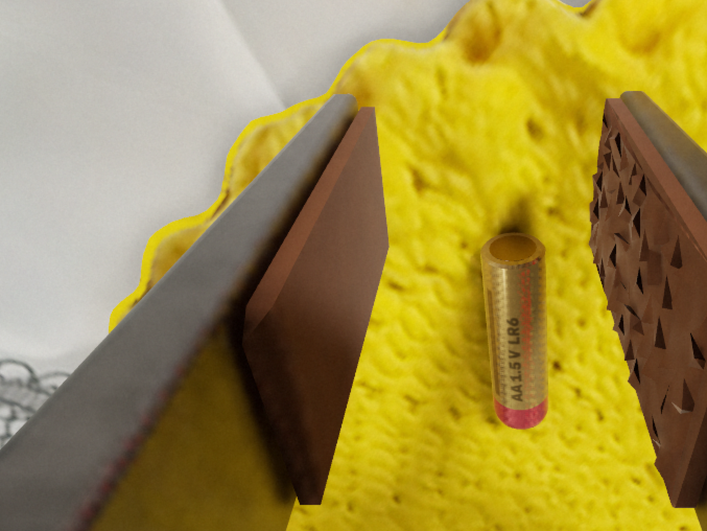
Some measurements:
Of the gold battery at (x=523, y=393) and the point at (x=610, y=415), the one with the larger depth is the point at (x=610, y=415).
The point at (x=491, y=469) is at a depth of 6.5 inches.
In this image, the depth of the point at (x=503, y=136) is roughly 4.2 inches.
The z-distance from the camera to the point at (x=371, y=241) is 3.1 inches.
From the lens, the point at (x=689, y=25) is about 3.7 inches away.
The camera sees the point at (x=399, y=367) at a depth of 5.6 inches.
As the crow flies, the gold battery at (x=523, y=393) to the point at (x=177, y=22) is 4.1 inches.
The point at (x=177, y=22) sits 4.4 inches from the camera.
